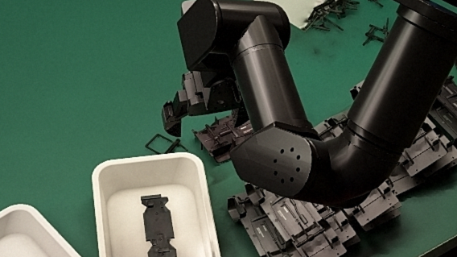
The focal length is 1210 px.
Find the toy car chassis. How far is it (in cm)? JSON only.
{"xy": [453, 97], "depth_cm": 211.2}
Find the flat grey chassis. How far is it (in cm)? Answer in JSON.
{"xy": [158, 251], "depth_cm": 194.1}
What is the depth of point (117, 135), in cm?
214.3
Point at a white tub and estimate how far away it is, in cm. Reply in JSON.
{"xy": [187, 178], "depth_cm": 203.5}
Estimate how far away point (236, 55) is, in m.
1.615
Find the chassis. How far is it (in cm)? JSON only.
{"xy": [310, 238], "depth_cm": 187.2}
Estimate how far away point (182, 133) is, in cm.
214.2
